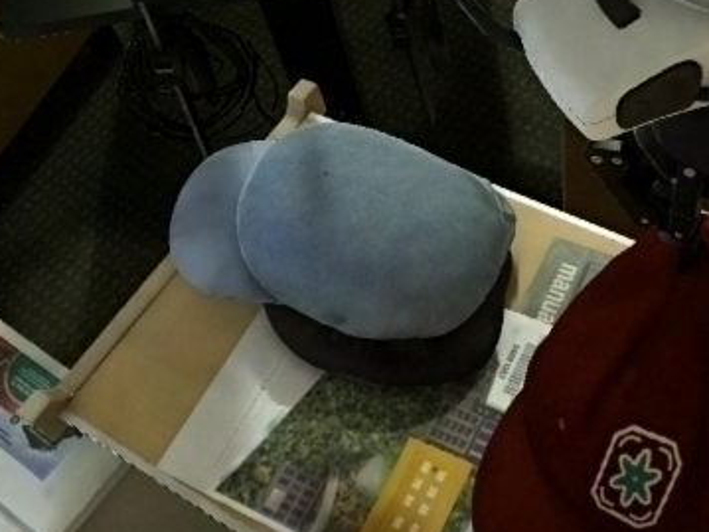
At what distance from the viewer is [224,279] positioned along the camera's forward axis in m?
0.71

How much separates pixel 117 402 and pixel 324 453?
179mm

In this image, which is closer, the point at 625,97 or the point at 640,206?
the point at 625,97

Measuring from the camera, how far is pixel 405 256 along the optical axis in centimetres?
62.3

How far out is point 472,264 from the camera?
25.15 inches

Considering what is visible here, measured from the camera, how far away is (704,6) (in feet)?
0.93

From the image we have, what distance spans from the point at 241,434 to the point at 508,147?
111.5 centimetres

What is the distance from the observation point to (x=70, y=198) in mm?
1836

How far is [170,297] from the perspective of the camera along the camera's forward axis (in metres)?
0.77

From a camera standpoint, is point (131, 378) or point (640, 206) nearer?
point (640, 206)

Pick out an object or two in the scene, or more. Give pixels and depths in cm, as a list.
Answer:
- brochure (291, 479): 65.2 cm
- open drawer (133, 404): 71.7 cm
- dark red cap (599, 513): 49.7 cm

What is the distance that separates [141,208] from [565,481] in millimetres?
1409

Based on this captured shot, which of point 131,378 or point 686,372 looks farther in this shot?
point 131,378

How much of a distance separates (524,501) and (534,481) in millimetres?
13

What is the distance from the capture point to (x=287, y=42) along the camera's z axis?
1.06 meters

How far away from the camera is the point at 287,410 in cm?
68.3

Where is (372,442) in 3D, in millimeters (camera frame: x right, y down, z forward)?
(14, 129, 653)

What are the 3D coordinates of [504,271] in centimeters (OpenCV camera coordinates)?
(11.8, 0.5, 69.2)
